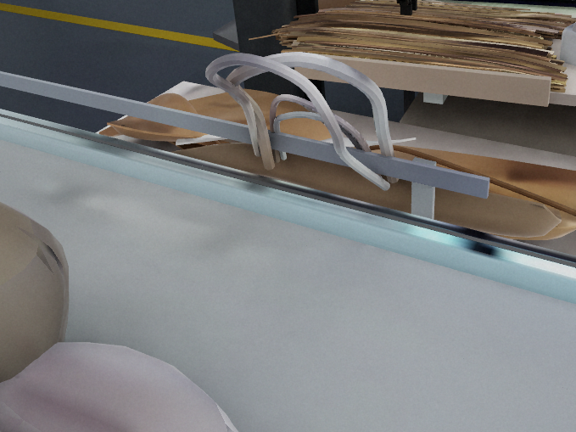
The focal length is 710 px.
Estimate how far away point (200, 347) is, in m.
0.674
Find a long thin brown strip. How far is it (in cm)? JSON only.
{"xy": [341, 32], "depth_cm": 121.7}
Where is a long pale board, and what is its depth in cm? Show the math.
Location: (382, 70)
Endpoints: (430, 93), (433, 65)
Apparent size = √((433 − 430)² + (93 − 65)²) = 28 px
True size ≈ 4.4 cm
Depth = focal length × true size ÷ apparent size = 710 × 4.4 ÷ 28 = 111.6 cm
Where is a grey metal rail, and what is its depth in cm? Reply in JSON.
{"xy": [44, 86], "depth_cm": 101.3}
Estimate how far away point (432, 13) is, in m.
1.258
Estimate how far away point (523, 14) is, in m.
1.216
